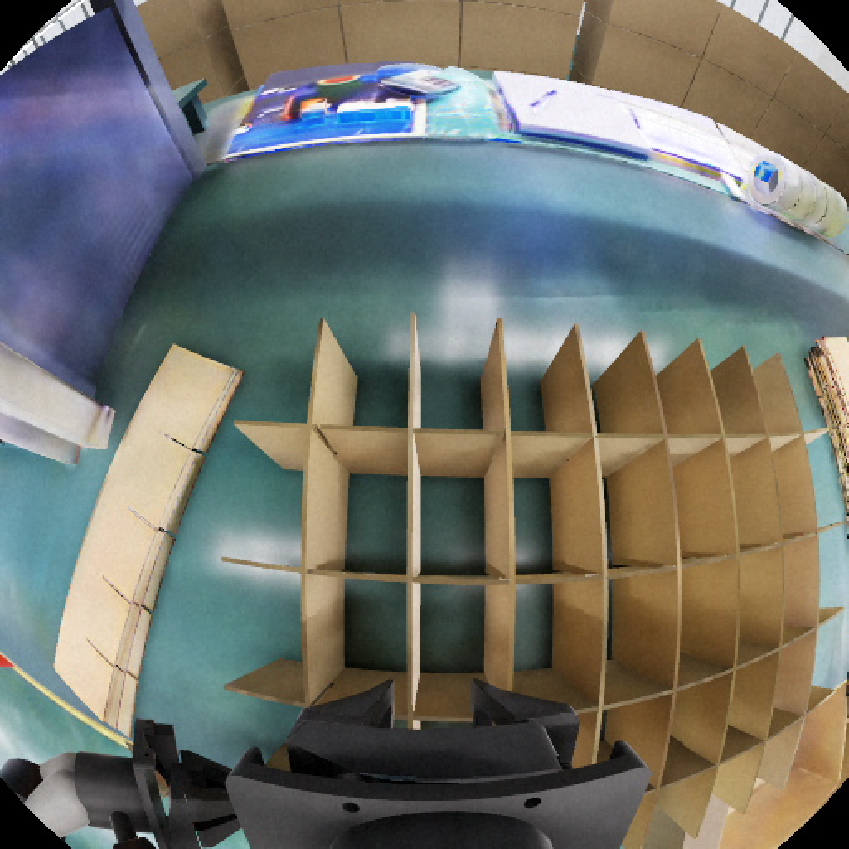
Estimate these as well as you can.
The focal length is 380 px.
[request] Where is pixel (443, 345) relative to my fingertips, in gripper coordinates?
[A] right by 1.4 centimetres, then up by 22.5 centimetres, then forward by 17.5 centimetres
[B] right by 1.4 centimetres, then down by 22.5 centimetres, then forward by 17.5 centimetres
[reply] A
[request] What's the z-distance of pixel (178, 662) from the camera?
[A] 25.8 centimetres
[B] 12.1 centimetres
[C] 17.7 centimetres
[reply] A
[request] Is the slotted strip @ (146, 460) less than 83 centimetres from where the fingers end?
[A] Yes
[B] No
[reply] A
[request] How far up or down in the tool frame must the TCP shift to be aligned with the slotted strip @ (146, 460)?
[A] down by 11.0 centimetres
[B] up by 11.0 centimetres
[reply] B
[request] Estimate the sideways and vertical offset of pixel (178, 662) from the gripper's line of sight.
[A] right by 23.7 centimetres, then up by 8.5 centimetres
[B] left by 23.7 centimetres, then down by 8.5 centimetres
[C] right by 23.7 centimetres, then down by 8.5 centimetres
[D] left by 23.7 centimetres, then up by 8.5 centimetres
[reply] B
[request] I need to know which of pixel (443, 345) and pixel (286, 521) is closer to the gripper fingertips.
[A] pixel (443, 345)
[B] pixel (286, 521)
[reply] B
